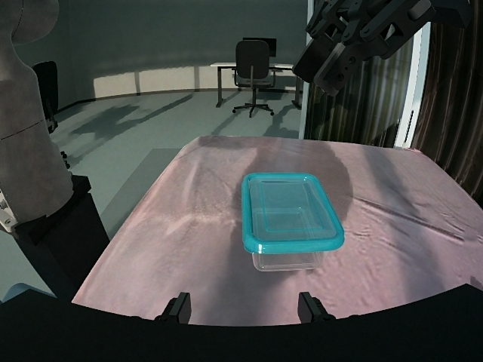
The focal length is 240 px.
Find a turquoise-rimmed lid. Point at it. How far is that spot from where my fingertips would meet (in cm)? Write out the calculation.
Where the fingertips would meet: at (244, 300), depth ~ 17.5 cm
Turquoise-rimmed lid: at (314, 223), depth ~ 24.5 cm
Forward = object depth - fingertip depth = 24.5 - 17.5 = 7.0 cm
Right of the fingertips ~ 7.6 cm
Down from the fingertips ~ -5.0 cm
Total distance = sqrt(forward**2 + right**2 + down**2) = sqrt(7.0**2 + 7.6**2 + (-5.0)**2) = 11.5 cm
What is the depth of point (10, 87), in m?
0.20
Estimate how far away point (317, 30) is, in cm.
17.4
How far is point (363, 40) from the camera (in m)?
0.13
